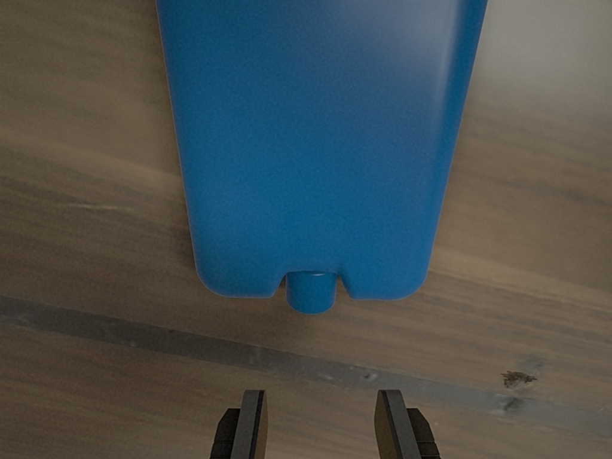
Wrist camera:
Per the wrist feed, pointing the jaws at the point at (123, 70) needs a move up.
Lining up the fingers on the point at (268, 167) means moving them 1.7 cm left and 7.9 cm up.
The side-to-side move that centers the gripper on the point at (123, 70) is 6.8 cm left.
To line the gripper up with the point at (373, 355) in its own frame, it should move 3.0 cm right and 2.9 cm down.
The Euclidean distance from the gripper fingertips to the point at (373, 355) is 6.8 cm.
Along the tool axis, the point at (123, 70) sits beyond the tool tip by 5.5 cm.
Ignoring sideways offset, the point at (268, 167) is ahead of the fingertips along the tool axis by 2.9 cm.
